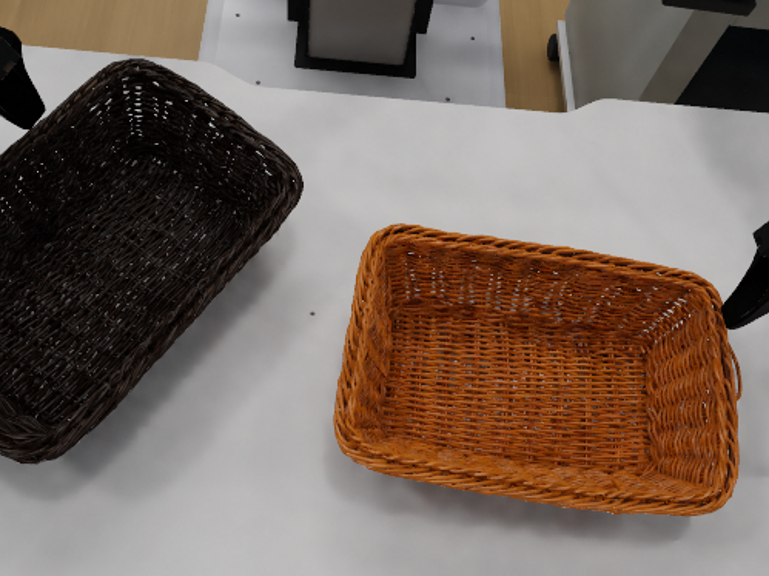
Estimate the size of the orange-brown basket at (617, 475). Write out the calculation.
Physical size ≈ 29.9 cm
Opposite edges: (345, 340), (736, 405)
Size in the image = √((736 - 345)² + (405 - 340)²) = 396 px
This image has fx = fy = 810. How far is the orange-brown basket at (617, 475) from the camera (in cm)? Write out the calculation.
Distance from the camera = focal length × physical size / size in the image = 810 × 29.9 / 396 = 61.2 cm
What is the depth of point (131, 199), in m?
0.704
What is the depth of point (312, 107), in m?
0.801
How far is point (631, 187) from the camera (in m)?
0.812
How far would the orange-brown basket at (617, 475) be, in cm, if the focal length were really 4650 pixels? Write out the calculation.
Distance from the camera = focal length × physical size / size in the image = 4650 × 29.9 / 396 = 351.1 cm
